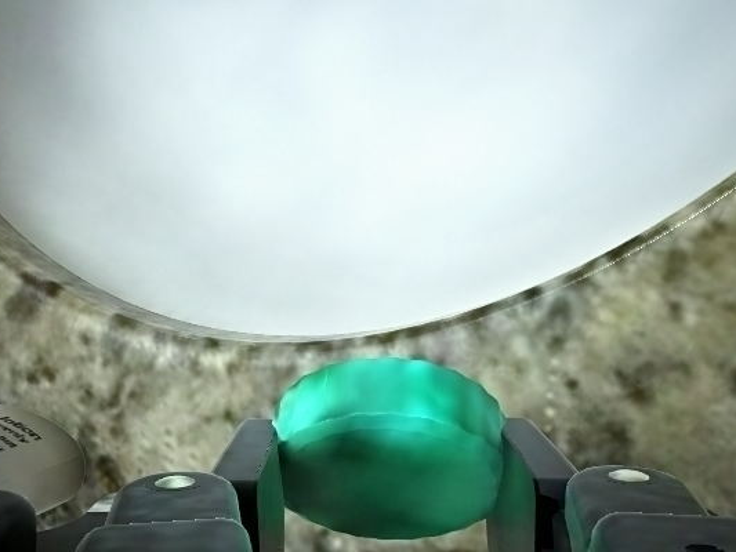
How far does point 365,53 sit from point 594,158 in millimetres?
120

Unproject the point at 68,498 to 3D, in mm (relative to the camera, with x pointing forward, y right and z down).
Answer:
(234, -86, 64)

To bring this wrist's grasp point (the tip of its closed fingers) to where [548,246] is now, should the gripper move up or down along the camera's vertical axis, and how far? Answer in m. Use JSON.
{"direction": "up", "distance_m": 0.042}

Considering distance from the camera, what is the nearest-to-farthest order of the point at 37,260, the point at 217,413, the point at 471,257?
the point at 217,413 < the point at 37,260 < the point at 471,257

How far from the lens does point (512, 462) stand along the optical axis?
105 mm

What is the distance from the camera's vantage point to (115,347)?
23.3 cm

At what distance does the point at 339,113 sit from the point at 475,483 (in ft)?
0.825

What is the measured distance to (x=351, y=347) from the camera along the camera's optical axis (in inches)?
8.30

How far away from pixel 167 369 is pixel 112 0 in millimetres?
219

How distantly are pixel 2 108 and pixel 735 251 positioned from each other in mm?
271

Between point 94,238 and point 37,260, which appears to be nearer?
point 37,260

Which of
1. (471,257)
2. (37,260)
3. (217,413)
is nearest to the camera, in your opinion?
(217,413)

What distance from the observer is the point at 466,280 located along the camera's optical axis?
0.263 meters

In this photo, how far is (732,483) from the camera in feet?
0.604

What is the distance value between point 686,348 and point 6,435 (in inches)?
6.90

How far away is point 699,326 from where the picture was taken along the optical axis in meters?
0.184

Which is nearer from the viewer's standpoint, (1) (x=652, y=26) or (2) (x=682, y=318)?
(2) (x=682, y=318)

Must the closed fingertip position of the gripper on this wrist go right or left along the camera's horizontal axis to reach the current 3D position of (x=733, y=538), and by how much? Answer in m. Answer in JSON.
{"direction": "right", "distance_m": 0.021}

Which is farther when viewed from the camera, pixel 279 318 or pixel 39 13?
pixel 39 13

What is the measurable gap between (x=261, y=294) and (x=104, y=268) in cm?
5.5

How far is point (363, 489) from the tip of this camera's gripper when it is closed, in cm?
1.1

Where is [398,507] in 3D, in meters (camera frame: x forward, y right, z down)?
(0.120, 0.004, 0.034)

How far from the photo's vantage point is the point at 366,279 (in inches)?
11.26

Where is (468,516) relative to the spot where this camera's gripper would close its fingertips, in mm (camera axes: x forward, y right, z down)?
(-6, 12, 3)

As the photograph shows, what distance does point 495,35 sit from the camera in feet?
1.068

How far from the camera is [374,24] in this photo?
1.150 feet

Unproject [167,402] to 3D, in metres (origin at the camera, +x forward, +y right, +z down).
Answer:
(0.229, -0.056, 0.035)
